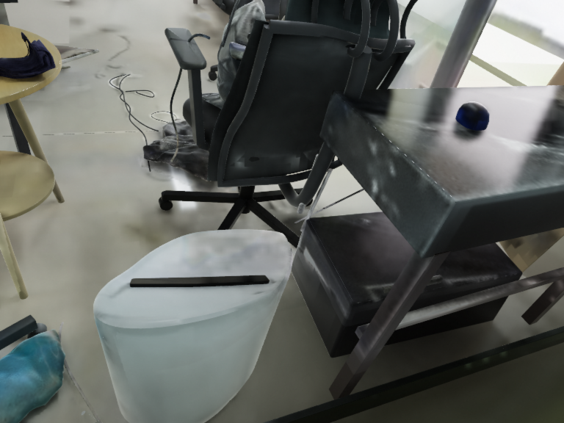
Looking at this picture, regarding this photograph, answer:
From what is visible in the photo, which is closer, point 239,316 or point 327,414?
point 239,316

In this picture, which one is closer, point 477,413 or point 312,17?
point 312,17

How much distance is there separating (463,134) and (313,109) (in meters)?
0.424

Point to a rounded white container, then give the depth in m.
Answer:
(214, 291), 0.877 m

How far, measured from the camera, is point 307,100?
1.120 meters

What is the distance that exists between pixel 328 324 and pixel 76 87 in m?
2.160

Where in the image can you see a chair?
[252,150]

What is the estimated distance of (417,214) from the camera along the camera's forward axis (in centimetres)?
78.4

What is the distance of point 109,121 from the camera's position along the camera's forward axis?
2255 millimetres

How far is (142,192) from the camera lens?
1.847 m

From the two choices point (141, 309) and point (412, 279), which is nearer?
point (141, 309)

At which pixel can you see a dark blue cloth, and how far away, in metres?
(31, 67), 1.047 metres

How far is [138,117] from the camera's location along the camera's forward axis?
7.681ft

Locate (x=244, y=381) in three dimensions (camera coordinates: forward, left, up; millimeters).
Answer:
(1103, 102, -460)

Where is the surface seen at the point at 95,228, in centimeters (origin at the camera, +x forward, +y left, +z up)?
(163.3, 74.9, -6.9)

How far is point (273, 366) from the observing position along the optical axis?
1.310 meters

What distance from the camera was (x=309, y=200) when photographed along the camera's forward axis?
49.45 inches

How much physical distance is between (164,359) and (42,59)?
32.67 inches

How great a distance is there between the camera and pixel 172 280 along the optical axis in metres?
0.902

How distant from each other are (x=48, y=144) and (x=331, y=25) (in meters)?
1.642
